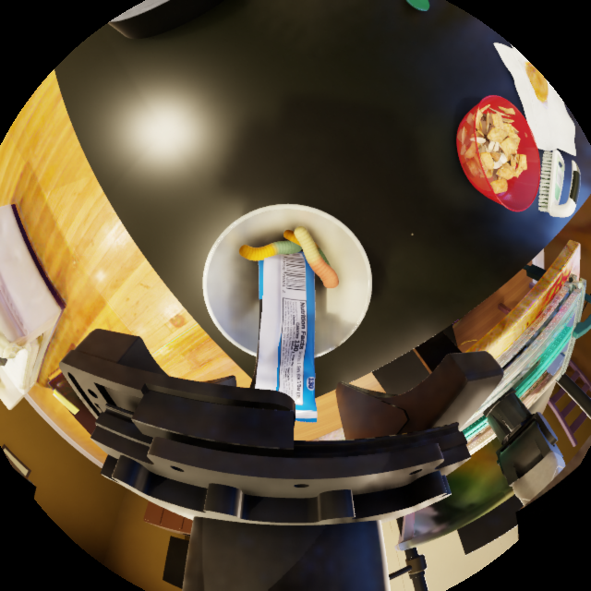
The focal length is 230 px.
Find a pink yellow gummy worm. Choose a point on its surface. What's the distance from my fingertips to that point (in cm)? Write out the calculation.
Where the fingertips would meet: at (286, 384), depth: about 15.4 cm
Pink yellow gummy worm: at (327, 274), depth: about 17.6 cm
Forward = object depth - fingertip depth = 17.6 - 15.4 = 2.2 cm
Right of the fingertips: about 3.1 cm
Down from the fingertips: about -7.9 cm
Total distance = sqrt(forward^2 + right^2 + down^2) = sqrt(2.2^2 + 3.1^2 + (-7.9)^2) = 8.8 cm
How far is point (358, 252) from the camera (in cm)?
14.1
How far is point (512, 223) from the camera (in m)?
0.189
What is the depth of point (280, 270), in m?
0.171
